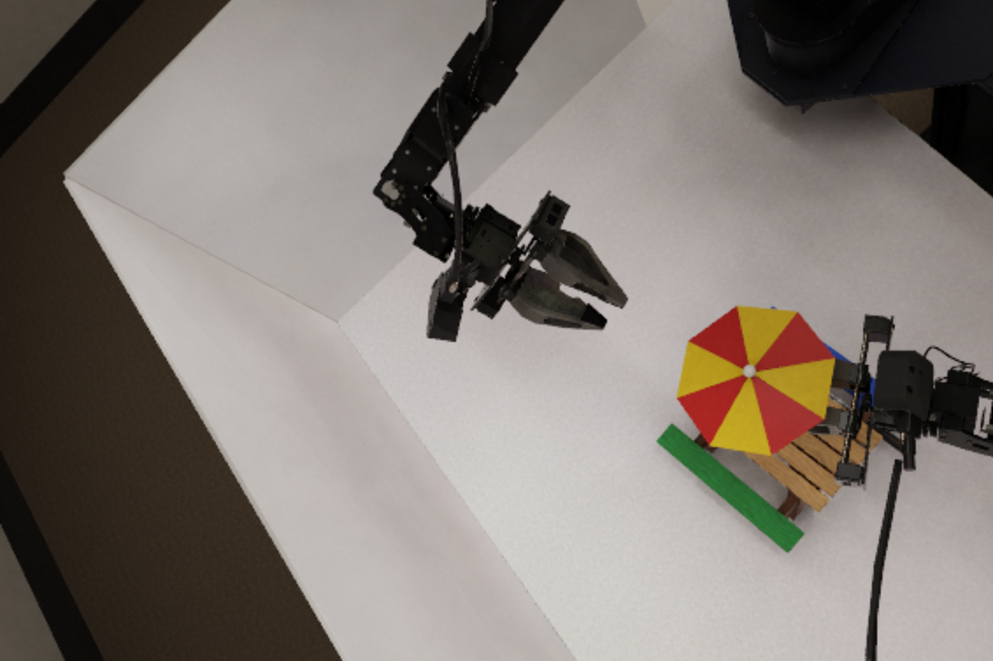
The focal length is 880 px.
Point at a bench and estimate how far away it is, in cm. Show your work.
Location: (688, 447)
Edge pixels: (663, 432), (796, 543)
Span in pixels = √((796 - 663)² + (543 - 432)²) = 173 px
True span ≈ 18.9 cm
Distance = focal length · true span / span in pixels = 880 · 18.9 / 173 = 96.1 cm
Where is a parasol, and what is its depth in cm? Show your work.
Location: (737, 381)
Edge pixels: (694, 423), (817, 336)
Span in pixels = √((817 - 694)² + (423 - 336)²) = 151 px
True span ≈ 12.9 cm
Distance = focal length · true span / span in pixels = 880 · 12.9 / 151 = 75.2 cm
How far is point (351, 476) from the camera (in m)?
0.883
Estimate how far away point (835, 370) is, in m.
0.765
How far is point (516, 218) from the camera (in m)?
1.201
